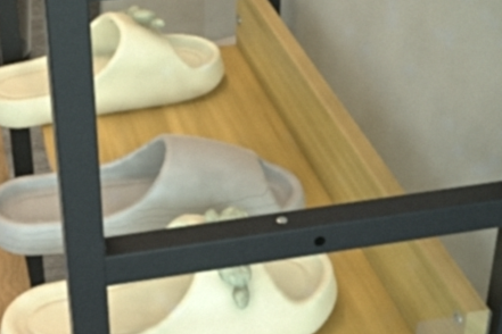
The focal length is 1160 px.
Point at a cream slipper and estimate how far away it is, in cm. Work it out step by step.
Pixel: (167, 73)
Edge pixels: (148, 10), (162, 104)
Size in the image = √((162 − 148)² + (104 − 10)²) = 95 px
Actual size ≈ 9.4 cm
Distance = focal length × actual size ÷ size in the image = 1160 × 9.4 ÷ 95 = 114.8 cm
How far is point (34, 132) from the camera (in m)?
2.86
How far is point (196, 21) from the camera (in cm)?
232.7
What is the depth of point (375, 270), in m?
0.93
